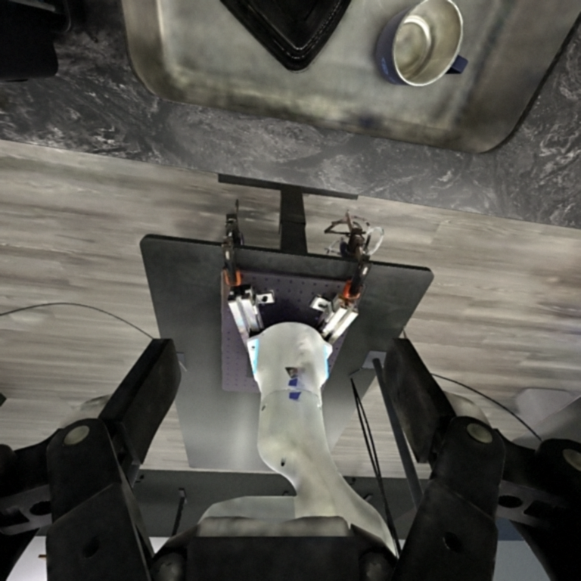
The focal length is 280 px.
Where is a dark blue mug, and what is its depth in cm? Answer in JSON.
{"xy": [424, 58], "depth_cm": 43.8}
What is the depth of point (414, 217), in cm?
140.5
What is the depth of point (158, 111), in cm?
37.1
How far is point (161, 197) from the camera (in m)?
1.320
